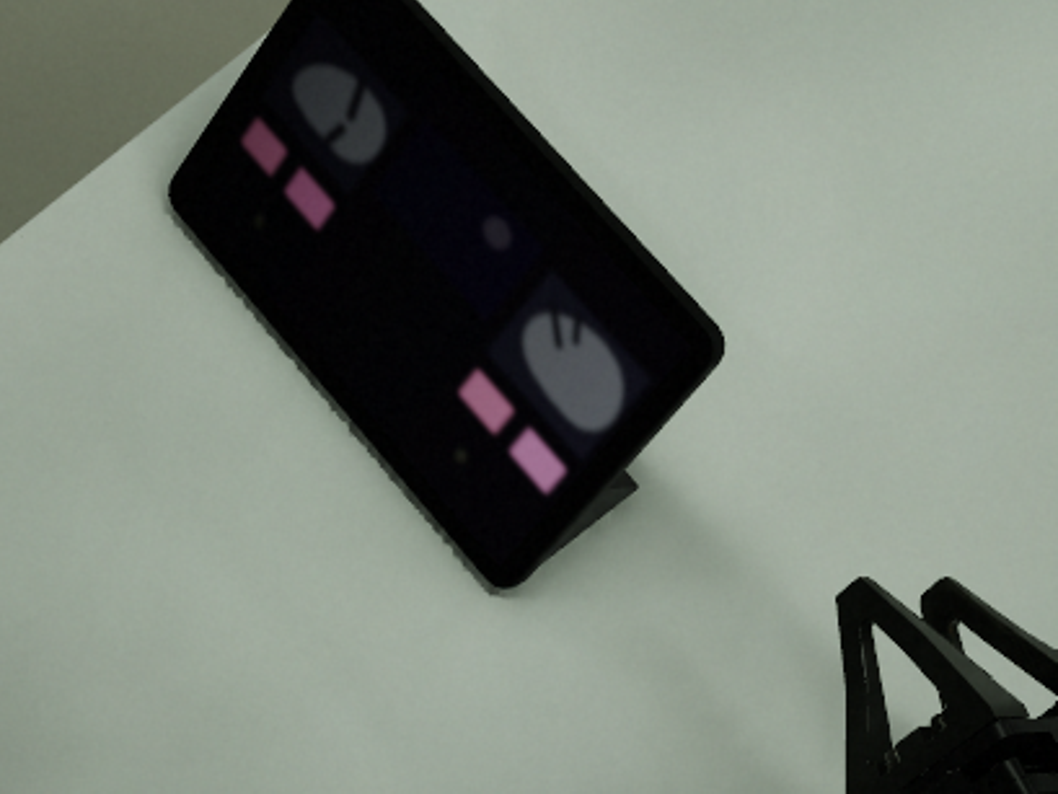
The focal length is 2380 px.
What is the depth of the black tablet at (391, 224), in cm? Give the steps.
Actual span ≈ 23.3 cm
Edges: (245, 66), (636, 489)
Span in pixels = √((636 − 245)² + (489 − 66)²) = 576 px
Depth = focal length × actual span / span in pixels = 2380 × 23.3 / 576 = 96.3 cm
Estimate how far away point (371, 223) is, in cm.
94.7
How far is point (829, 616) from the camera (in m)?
0.94
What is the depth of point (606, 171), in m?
1.02
